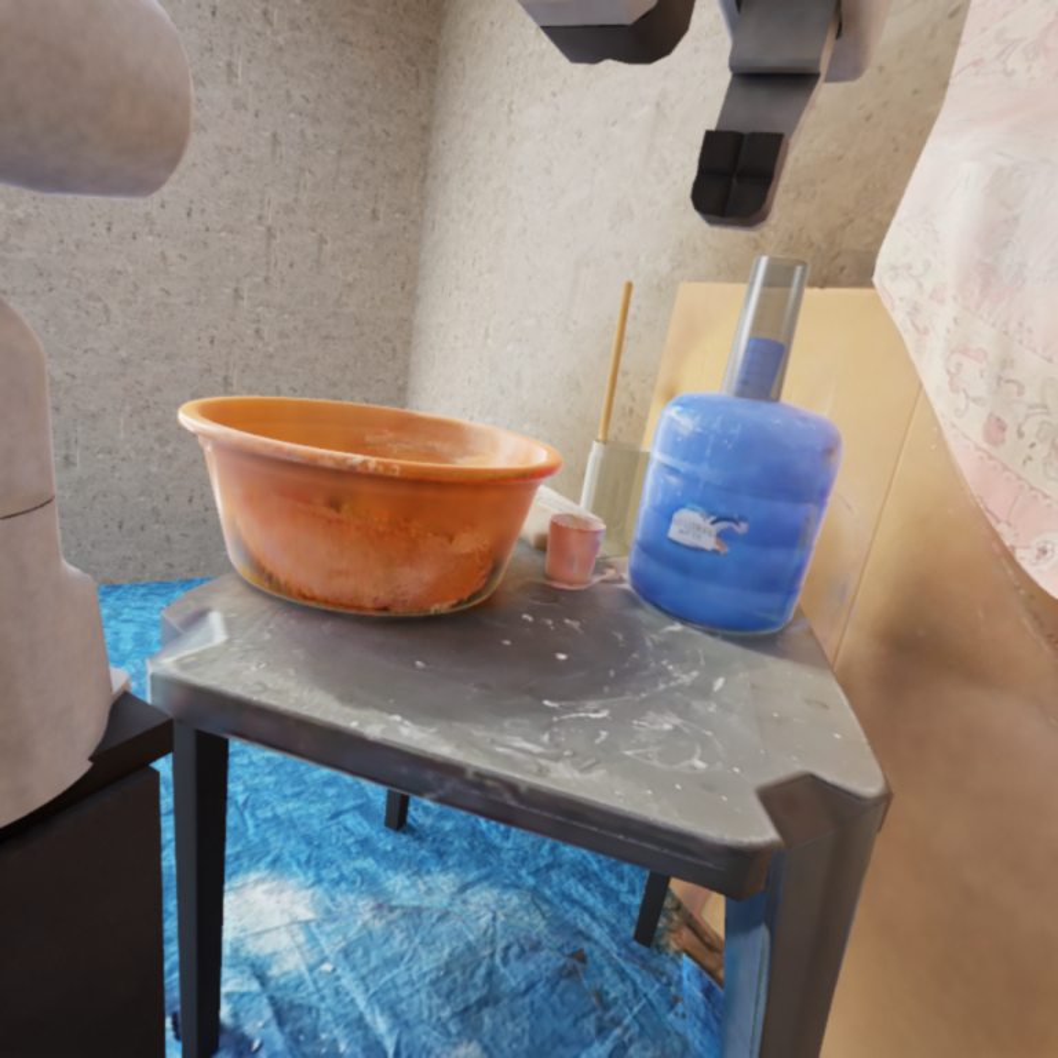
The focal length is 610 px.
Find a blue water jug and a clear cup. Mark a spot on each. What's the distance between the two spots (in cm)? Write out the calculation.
Blue water jug: pixel (736, 510), depth ≈ 74.1 cm
Clear cup: pixel (773, 313), depth ≈ 73.9 cm
Gap in the image plane ≈ 24.1 cm
Depth gap = 74.1 - 73.9 = 0.2 cm
Total distance = √(gap in the image plane² + depth gap²) = √(24.1² + 0.2²) = 24.1 cm
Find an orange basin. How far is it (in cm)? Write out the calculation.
Position in the image: (464, 513)
Opposite edges: (213, 490), (521, 529)
Apparent size = √((521 - 213)² + (529 - 490)²) = 310 px
Physical size ≈ 33.9 cm
Distance = focal length · physical size / apparent size = 610 · 33.9 / 310 = 66.7 cm
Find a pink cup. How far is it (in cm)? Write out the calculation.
Position in the image: (569, 554)
Opposite edges: (548, 544), (597, 552)
Apparent size = √((597 - 548)² + (552 - 544)²) = 50 px
Physical size ≈ 7.1 cm
Distance = focal length · physical size / apparent size = 610 · 7.1 / 50 = 86.6 cm
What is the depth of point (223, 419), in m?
0.779
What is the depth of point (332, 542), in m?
0.622
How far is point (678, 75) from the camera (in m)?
1.290
